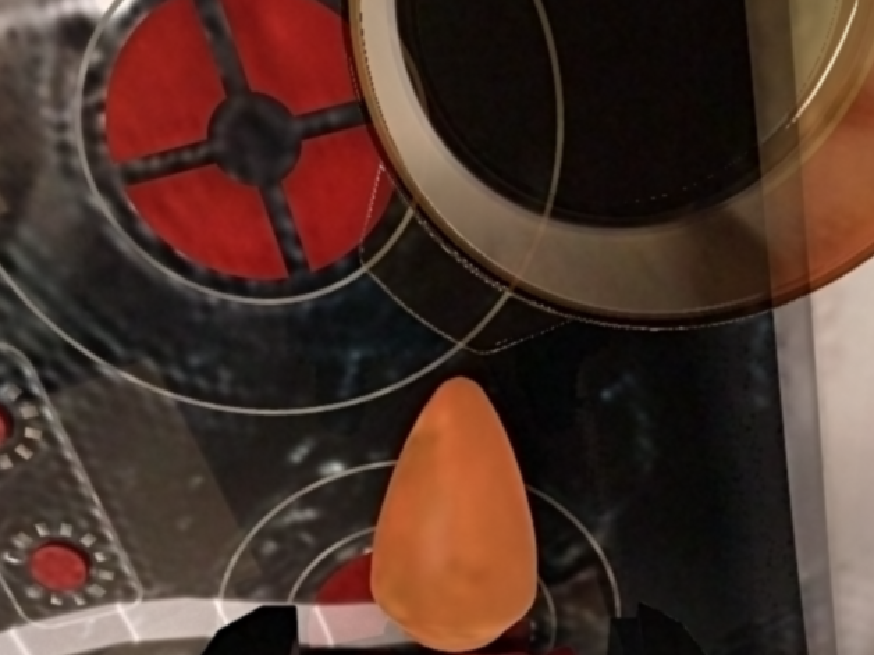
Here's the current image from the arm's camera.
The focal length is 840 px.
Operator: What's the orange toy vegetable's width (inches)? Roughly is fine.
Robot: 1 in
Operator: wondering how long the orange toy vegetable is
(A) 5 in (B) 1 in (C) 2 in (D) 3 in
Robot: (C) 2 in
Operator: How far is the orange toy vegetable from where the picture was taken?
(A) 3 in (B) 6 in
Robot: (B) 6 in
